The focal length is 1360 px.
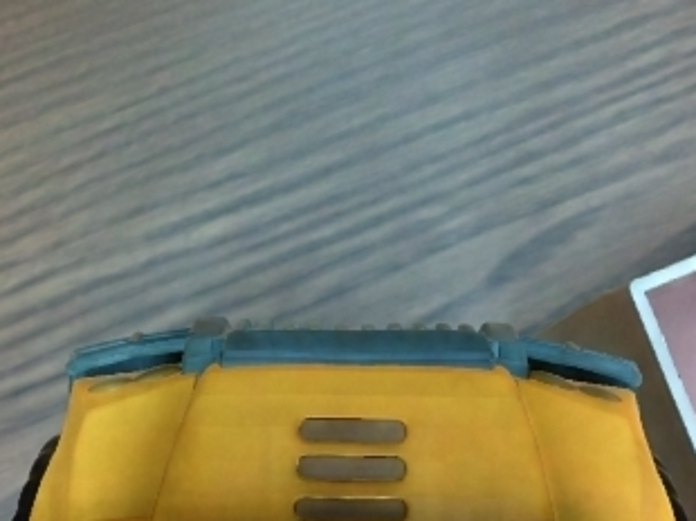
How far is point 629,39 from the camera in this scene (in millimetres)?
261

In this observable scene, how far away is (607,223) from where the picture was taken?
10.06 inches

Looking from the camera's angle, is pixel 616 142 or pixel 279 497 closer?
pixel 279 497

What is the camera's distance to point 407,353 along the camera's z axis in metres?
0.113

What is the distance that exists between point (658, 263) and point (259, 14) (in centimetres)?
8.9

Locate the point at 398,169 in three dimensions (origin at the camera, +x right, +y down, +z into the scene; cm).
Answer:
(0.9, -1.7, 25.5)

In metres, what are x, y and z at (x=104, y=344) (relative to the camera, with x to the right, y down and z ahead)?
(-0.024, 0.008, 0.130)

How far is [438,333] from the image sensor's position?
117mm

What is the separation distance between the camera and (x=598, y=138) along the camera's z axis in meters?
0.258

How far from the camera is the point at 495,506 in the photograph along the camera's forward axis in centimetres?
10.5

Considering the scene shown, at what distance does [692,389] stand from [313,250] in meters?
0.073

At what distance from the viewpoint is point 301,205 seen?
254mm

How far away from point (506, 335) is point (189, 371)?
0.096ft

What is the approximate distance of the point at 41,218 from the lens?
0.825ft

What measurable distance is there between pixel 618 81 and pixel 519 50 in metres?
0.020

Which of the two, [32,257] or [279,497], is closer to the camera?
[279,497]

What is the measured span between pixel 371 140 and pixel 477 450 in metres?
0.154

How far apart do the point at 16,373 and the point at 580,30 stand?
124 mm

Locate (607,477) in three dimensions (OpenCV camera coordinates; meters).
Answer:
(0.021, 0.018, 0.112)

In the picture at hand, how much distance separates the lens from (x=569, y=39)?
0.260m
